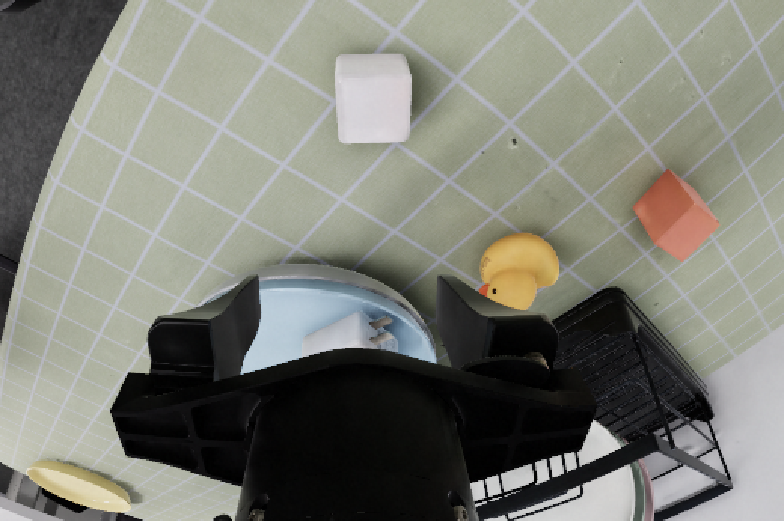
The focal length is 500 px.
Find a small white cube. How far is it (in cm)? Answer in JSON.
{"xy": [386, 95], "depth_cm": 20.7}
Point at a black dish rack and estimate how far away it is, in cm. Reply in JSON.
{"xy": [599, 339], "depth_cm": 34.7}
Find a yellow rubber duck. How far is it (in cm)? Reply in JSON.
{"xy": [513, 264], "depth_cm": 28.4}
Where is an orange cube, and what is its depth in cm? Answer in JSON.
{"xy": [676, 202], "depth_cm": 24.3}
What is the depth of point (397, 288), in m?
0.33
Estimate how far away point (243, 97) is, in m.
0.24
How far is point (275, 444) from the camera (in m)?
0.10
